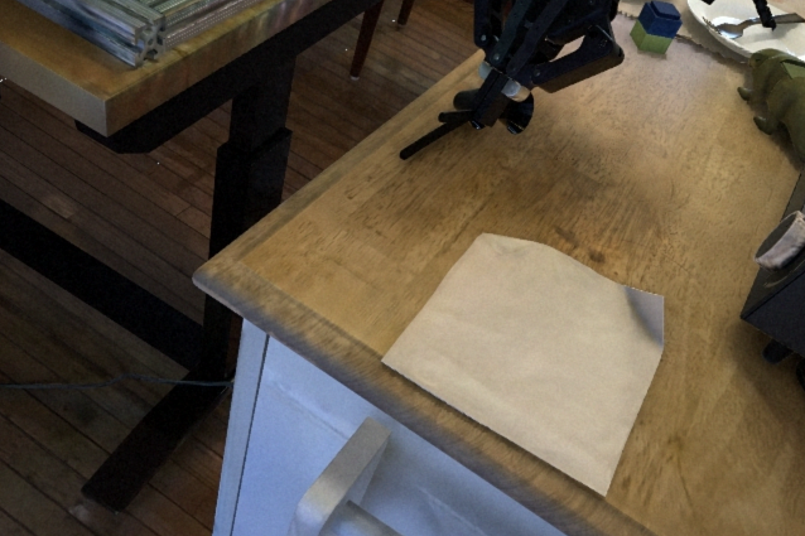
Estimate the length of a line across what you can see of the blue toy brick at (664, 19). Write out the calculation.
Real size: about 4.5 cm
Edge pixels: (639, 15), (682, 22)
Apparent size = sqrt((682 - 639)^2 + (22 - 15)^2) = 44 px
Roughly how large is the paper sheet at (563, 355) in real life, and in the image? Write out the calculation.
Real size: about 14.6 cm
Edge pixels: (440, 282), (643, 402)
Apparent size = sqrt((643 - 440)^2 + (402 - 282)^2) = 236 px
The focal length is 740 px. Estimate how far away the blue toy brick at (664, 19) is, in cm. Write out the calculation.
Depth = focal length * real size / apparent size = 740 * 4.5 / 44 = 75.7 cm
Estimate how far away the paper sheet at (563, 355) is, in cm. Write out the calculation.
Depth = focal length * real size / apparent size = 740 * 14.6 / 236 = 45.8 cm
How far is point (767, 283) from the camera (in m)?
0.496
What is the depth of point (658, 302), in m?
0.485
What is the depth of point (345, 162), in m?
0.548
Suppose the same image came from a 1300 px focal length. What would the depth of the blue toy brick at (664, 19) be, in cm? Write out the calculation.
Depth = focal length * real size / apparent size = 1300 * 4.5 / 44 = 133.0 cm
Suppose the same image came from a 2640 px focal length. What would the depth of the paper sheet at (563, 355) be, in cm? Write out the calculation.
Depth = focal length * real size / apparent size = 2640 * 14.6 / 236 = 163.3 cm
